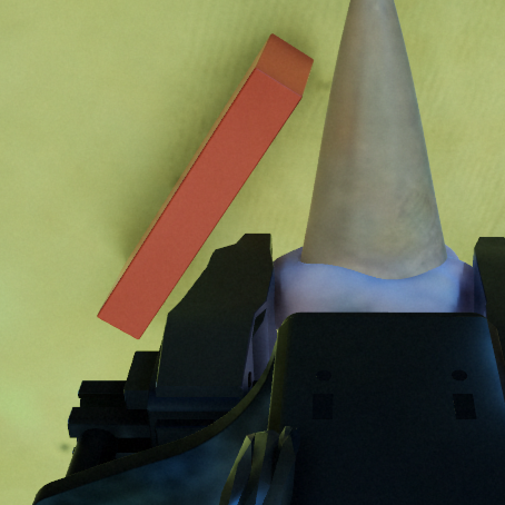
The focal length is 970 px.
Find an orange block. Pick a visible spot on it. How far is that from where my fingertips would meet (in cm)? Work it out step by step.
Where the fingertips would meet: pixel (371, 278), depth: about 19.6 cm
Orange block: pixel (216, 161), depth: about 24.1 cm
Ahead = object depth - fingertip depth = 24.1 - 19.6 = 4.5 cm
Right of the fingertips: about -3.7 cm
Down from the fingertips: about -2.5 cm
Distance = sqrt(ahead^2 + right^2 + down^2) = sqrt(4.5^2 + (-3.7)^2 + (-2.5)^2) = 6.3 cm
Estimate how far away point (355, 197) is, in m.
0.175
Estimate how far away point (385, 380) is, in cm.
11.2
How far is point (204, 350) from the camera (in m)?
0.153
